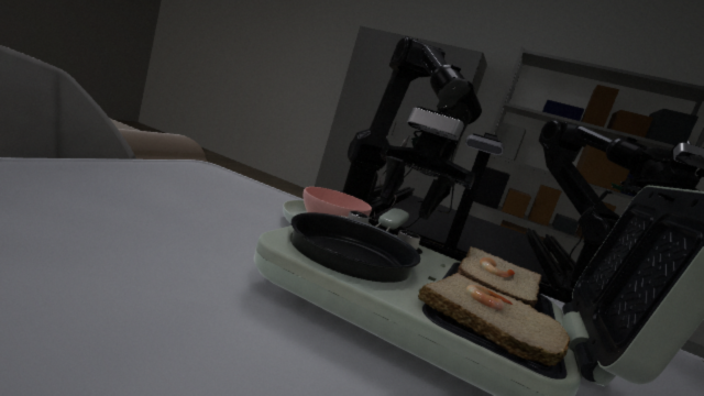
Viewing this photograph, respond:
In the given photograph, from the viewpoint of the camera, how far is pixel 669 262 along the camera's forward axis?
0.344 metres

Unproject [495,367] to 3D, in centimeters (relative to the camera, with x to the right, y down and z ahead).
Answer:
(12.4, 14.7, 35.0)

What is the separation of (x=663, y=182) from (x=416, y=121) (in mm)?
464

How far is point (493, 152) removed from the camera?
95.3 centimetres

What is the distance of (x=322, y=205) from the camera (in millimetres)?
700

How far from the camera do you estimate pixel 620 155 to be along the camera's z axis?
2.813 feet

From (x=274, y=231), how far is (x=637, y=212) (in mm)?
426

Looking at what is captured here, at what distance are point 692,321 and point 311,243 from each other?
1.073ft

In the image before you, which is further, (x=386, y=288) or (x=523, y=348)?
(x=386, y=288)

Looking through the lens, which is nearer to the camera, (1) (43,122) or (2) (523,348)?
(2) (523,348)

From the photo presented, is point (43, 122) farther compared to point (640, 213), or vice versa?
point (43, 122)

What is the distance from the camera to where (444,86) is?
0.700m

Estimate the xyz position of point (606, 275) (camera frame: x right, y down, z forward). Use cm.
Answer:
(29.7, 9.1, 47.2)

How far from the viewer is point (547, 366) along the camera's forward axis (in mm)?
354

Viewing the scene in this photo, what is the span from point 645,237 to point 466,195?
0.622 meters

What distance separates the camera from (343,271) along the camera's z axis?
426mm

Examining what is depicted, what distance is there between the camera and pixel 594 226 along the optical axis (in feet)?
2.833
